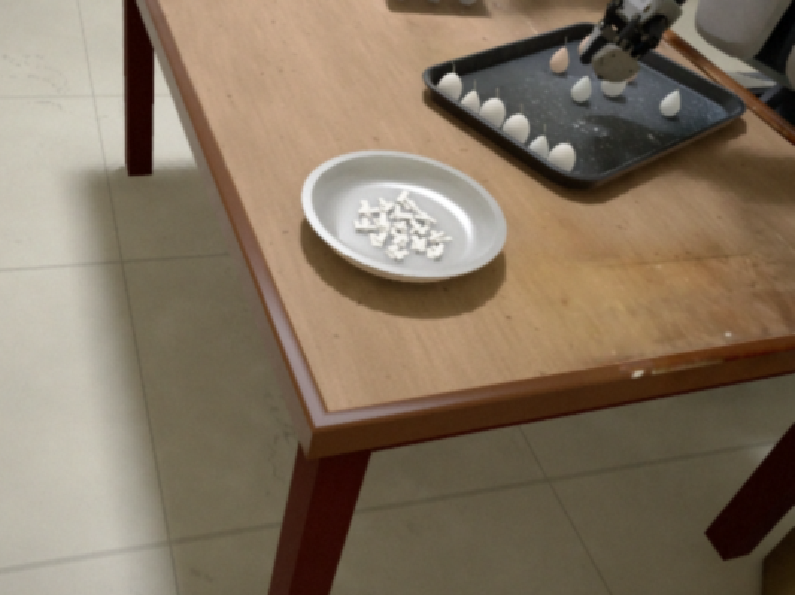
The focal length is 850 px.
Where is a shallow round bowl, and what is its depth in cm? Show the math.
Position in the image: (442, 185)
Opposite edges: (303, 191), (503, 242)
Apparent size = sqrt((503 - 303)^2 + (242 - 191)^2) = 206 px
Actual size ≈ 20.7 cm
Distance from the camera = focal length * actual size / apparent size = 850 * 20.7 / 206 = 85.4 cm
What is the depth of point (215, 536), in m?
1.20
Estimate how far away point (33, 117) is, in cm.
190.5
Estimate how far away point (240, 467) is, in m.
1.29
